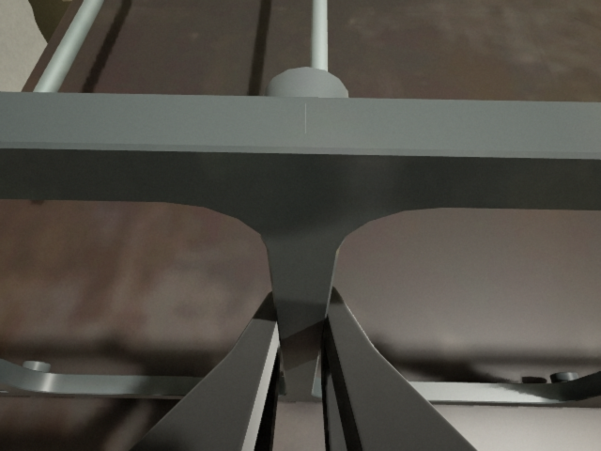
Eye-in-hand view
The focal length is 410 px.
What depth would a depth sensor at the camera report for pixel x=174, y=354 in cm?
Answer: 21.8 cm
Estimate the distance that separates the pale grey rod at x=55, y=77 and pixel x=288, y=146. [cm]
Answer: 19.7 cm
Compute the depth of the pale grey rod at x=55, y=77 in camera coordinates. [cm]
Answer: 19.2 cm
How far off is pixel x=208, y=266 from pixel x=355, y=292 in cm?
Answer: 8.8 cm
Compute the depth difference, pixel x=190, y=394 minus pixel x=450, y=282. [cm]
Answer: -17.3 cm
